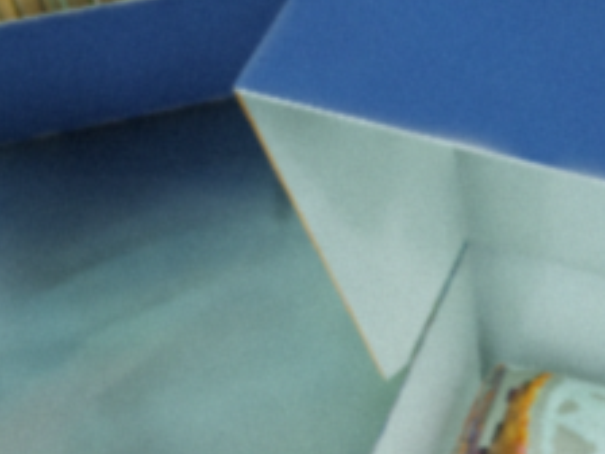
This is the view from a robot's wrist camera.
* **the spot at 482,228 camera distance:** 0.20 m
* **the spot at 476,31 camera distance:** 0.09 m
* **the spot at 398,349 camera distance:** 0.17 m
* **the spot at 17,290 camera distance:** 0.28 m
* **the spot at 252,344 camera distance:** 0.26 m
